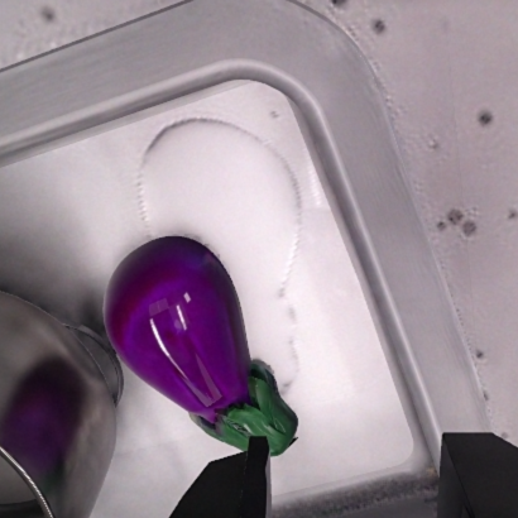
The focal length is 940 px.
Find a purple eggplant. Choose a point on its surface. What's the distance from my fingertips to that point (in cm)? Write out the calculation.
Where the fingertips would meet: pixel (357, 490), depth ≈ 17.1 cm
Purple eggplant: pixel (147, 310), depth ≈ 25.6 cm
Ahead = object depth - fingertip depth = 25.6 - 17.1 = 8.5 cm
Right of the fingertips ≈ -5.5 cm
Down from the fingertips ≈ -3.2 cm
Total distance = sqrt(ahead^2 + right^2 + down^2) = sqrt(8.5^2 + (-5.5)^2 + (-3.2)^2) = 10.6 cm
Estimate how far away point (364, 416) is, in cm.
29.3
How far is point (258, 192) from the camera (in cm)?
26.3
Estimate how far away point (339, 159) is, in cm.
18.4
